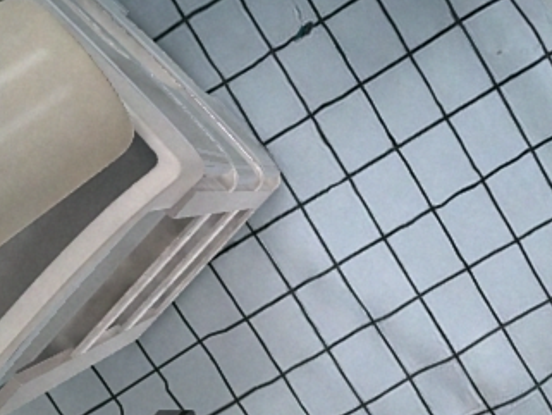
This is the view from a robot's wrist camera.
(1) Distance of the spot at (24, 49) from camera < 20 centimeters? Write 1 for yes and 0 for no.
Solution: 0
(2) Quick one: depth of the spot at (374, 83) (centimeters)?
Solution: 46.7 centimeters
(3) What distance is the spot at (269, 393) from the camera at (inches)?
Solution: 19.1 inches
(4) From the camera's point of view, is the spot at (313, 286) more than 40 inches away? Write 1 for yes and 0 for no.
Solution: 0
